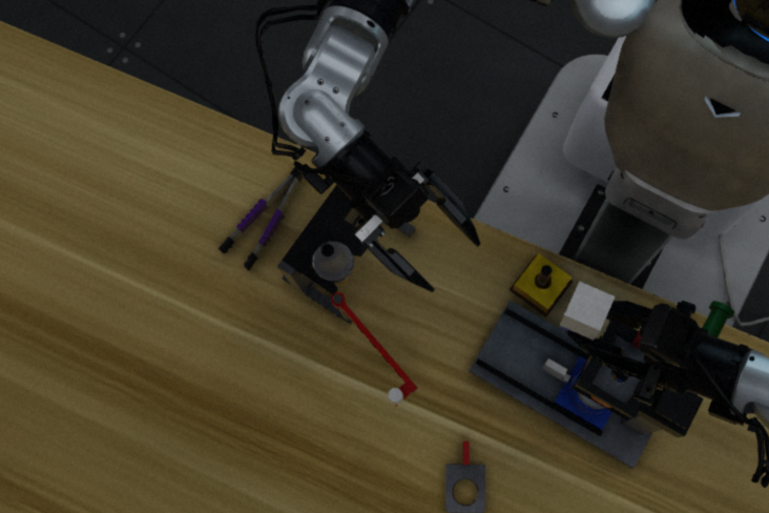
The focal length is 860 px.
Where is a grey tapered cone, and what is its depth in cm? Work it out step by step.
Position in the image: (338, 262)
Opposite edges: (315, 252), (352, 271)
Apparent span = sqrt((352 - 315)**2 + (271 - 252)**2) = 42 px
Real span ~ 4.6 cm
Depth = focal length * real span / apparent span = 860 * 4.6 / 42 = 94.2 cm
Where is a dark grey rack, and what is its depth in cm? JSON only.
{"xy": [343, 223], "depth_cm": 94.7}
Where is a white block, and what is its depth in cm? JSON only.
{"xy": [588, 307], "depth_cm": 69.3}
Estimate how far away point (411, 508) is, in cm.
95.8
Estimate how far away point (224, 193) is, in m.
1.07
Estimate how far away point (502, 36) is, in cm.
193.7
